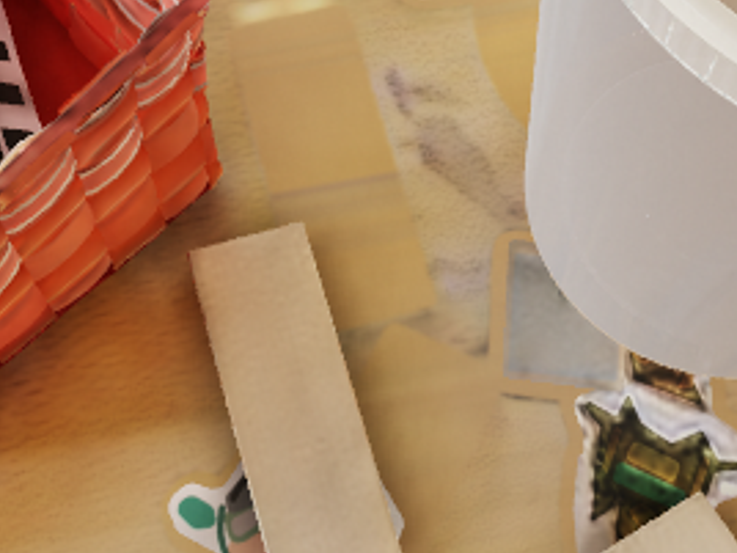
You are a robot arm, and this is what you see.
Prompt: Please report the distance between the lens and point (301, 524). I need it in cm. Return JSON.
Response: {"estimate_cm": 25.6}

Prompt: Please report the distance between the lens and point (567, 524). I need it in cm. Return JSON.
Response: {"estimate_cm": 27.1}

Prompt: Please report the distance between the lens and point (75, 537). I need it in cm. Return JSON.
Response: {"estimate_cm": 26.8}

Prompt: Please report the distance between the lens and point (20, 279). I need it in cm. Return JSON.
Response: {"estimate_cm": 24.7}

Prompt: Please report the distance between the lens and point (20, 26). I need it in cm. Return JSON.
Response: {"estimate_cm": 30.6}

